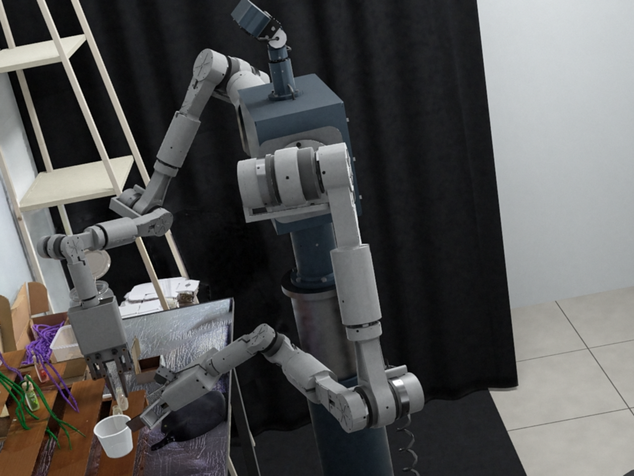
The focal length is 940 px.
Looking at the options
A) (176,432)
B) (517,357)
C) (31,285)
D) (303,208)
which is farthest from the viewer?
(517,357)

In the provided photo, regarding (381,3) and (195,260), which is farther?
(195,260)

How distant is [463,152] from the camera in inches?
115.49

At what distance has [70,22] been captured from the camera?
2.696 meters

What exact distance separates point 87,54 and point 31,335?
2.696ft

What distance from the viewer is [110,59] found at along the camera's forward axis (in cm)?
275.6

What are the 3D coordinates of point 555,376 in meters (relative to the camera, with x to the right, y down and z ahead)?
(0.828, 0.478, 3.270)

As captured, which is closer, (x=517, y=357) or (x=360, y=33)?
(x=360, y=33)

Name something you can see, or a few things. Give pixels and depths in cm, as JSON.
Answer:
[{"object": "cream rack", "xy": [57, 184], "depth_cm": 265.8}, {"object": "plastic measuring cup", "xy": [110, 438], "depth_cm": 180.1}, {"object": "white box", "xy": [171, 287], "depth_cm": 288.9}]

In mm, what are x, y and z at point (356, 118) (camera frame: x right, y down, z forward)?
(120, -362, 2864)

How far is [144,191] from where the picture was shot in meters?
2.127

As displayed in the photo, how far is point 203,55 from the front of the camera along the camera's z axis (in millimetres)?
2075

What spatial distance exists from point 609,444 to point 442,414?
0.556m

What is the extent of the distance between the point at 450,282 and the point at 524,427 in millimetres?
521

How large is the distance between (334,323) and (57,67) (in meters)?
1.357

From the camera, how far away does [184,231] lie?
296.4 centimetres

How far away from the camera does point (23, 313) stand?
8.021 ft

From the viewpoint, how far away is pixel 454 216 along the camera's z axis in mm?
3003
